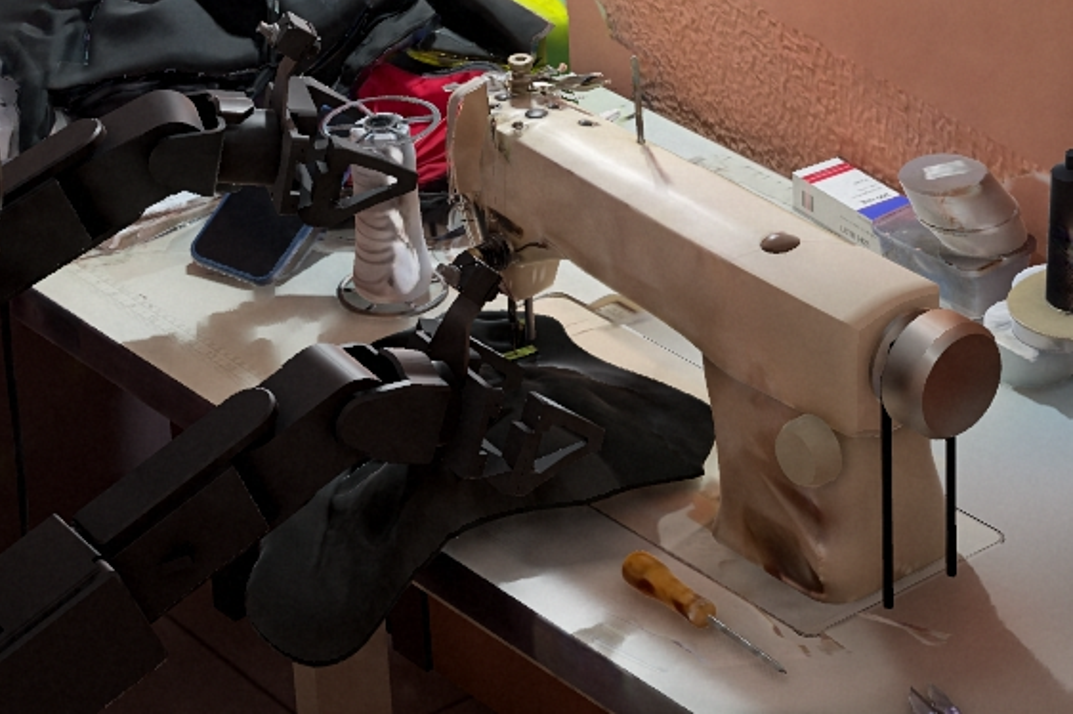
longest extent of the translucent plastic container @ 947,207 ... 0.1 metres.
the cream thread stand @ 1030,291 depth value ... 2.8 metres.
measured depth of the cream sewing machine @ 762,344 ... 2.6 metres.
